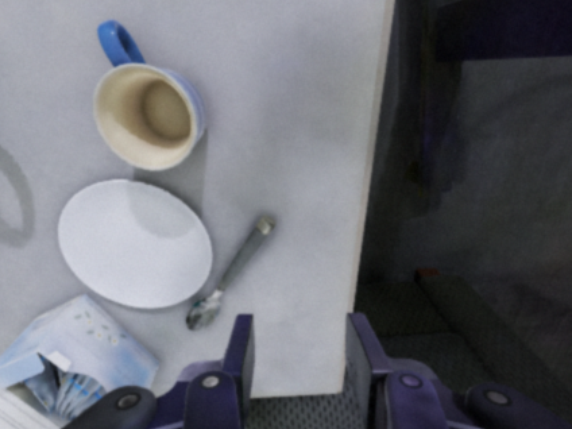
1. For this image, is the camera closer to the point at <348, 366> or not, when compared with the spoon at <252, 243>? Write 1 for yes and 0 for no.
1
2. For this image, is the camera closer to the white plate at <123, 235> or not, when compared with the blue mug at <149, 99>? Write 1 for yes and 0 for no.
0
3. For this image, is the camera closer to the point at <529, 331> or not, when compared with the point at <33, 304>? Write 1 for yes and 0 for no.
0
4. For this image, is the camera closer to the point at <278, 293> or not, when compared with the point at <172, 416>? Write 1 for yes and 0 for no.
0
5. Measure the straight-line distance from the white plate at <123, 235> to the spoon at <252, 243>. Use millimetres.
Around 125 millimeters
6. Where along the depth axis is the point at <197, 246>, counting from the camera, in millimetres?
Around 301 millimeters
